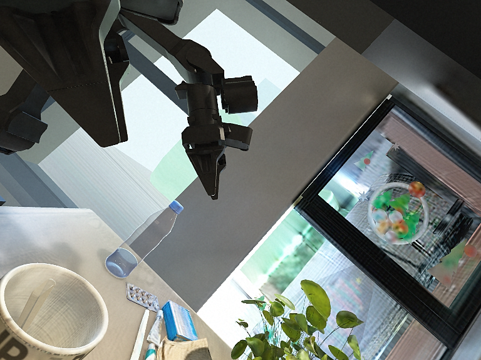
- What gripper opening do I need for the clear water bottle seen at 123,261? Tell me briefly.
- Maybe 6.2cm.
- Along the viewing direction, how far away is the small white tube seen at 152,335? Tell me briefly.
- Somewhere near 45.6cm.
- Tell me how far into the scene the silver blister pack sits, measured from the camera. Tell me briefly.
- 54.7cm, roughly.
